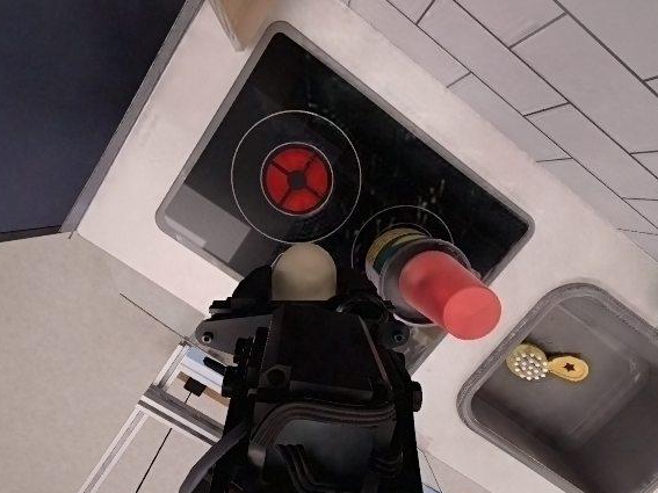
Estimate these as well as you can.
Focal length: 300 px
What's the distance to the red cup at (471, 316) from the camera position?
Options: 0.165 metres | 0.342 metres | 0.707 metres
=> 0.165 metres
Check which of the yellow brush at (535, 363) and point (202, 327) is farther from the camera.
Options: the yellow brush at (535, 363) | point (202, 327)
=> the yellow brush at (535, 363)
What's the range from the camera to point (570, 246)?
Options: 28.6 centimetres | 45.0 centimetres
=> 28.6 centimetres
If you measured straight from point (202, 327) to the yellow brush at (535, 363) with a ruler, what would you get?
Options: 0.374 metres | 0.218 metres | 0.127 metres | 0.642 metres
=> 0.374 metres
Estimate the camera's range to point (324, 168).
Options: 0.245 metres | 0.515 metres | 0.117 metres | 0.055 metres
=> 0.245 metres
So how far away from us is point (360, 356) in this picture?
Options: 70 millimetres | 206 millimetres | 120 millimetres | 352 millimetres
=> 70 millimetres
